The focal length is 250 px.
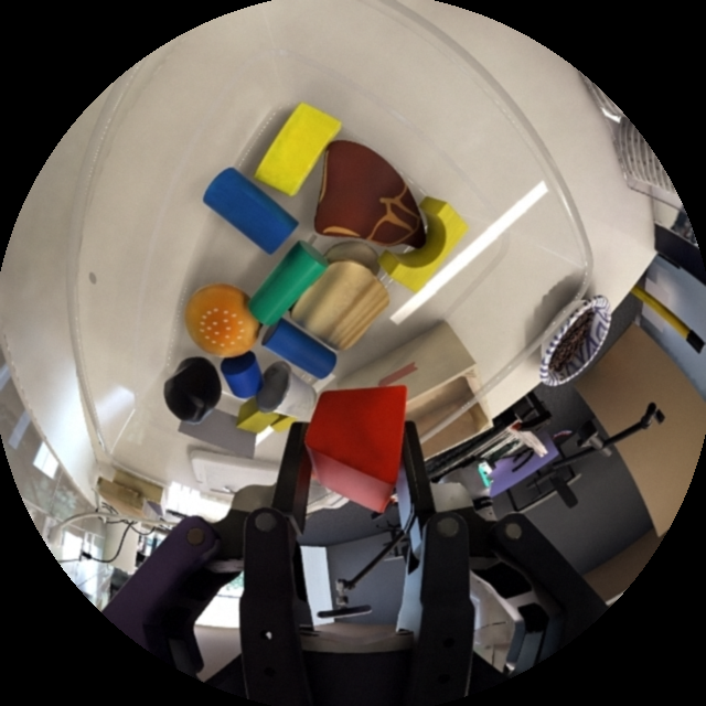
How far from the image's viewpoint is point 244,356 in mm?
208

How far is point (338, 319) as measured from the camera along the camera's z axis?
0.199 meters

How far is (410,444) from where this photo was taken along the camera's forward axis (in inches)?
3.05

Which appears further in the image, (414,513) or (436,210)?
(436,210)

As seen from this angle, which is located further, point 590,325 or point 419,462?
point 590,325

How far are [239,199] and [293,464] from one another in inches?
5.50

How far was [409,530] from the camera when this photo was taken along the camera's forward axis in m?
0.064

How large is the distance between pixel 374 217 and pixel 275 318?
9.9 cm

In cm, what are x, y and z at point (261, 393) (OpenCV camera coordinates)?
(-8.8, 3.9, 22.8)

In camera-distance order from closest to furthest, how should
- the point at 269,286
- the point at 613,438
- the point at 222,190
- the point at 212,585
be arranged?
the point at 212,585, the point at 222,190, the point at 269,286, the point at 613,438

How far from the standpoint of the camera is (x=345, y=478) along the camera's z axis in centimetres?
7.7

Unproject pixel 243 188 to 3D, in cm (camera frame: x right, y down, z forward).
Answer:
(-6.4, -9.6, 11.4)

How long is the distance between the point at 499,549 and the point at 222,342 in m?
0.211

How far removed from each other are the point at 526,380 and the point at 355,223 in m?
0.340

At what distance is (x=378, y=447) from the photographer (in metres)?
0.073

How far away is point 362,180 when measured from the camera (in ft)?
0.439

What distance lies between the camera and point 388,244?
16.5 cm
